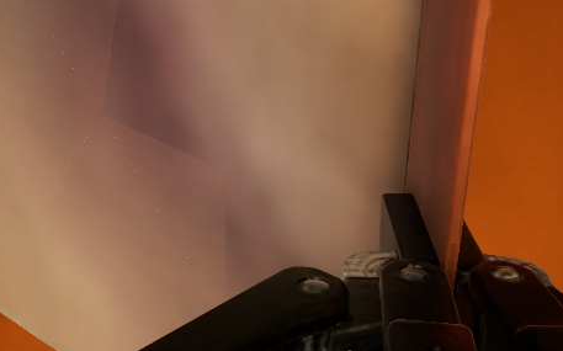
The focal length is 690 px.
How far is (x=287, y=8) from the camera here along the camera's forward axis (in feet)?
0.59

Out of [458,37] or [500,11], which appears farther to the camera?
[500,11]

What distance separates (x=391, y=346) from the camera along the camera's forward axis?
9.3cm

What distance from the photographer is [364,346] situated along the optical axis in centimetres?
11.7

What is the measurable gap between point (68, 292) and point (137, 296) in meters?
0.05

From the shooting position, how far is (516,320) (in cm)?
10.8

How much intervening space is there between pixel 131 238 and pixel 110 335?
2.13 inches

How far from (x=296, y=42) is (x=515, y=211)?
0.26 metres

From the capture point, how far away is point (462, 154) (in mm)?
116

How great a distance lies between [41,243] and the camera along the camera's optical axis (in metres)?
0.30

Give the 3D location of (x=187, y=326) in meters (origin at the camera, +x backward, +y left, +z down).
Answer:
(-0.103, 0.014, 0.023)

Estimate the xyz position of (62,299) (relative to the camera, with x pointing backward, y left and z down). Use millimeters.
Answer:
(-299, 96, 55)

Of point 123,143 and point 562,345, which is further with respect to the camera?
point 123,143

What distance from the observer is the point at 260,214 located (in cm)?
20.6

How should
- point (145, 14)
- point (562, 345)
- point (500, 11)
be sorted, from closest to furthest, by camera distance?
point (562, 345) → point (145, 14) → point (500, 11)

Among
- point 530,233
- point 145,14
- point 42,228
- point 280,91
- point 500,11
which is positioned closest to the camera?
point 280,91

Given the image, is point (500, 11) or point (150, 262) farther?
point (500, 11)

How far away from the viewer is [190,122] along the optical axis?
21.4cm

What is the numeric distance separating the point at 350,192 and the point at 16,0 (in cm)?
15.5

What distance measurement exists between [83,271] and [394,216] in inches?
6.74

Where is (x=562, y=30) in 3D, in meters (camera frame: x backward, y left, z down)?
(-0.354, -0.142, -0.074)

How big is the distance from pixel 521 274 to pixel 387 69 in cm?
6.3

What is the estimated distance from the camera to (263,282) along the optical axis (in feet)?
0.38
